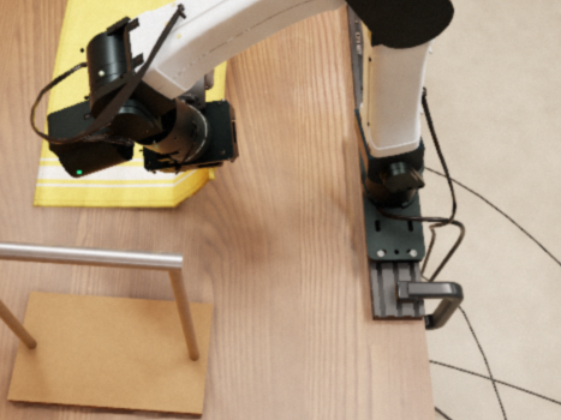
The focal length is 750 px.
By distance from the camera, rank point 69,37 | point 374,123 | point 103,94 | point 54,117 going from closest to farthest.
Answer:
point 103,94
point 54,117
point 374,123
point 69,37

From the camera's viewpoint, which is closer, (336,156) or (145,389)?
(145,389)

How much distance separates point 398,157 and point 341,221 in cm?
17.2

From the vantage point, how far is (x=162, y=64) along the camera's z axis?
60.9 centimetres

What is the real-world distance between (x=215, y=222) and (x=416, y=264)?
25.6cm

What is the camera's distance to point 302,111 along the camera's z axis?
1038 mm

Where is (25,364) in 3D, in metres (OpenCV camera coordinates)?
(-0.292, 0.177, 0.850)

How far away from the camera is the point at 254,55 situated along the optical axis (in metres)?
1.08

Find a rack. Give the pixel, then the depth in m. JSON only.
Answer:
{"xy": [148, 335], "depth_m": 0.871}

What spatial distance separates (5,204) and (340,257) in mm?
435

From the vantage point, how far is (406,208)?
3.060 ft

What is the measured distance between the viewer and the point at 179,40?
60.0 cm

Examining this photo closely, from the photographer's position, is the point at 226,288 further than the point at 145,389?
Yes

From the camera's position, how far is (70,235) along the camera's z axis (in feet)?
3.08

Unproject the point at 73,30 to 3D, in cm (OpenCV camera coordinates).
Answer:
(-30.0, -26.1, 108.3)

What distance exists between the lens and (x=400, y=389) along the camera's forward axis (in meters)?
0.87

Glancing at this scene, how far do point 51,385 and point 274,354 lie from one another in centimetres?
25.8

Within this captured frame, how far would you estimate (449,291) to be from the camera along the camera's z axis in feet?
2.89
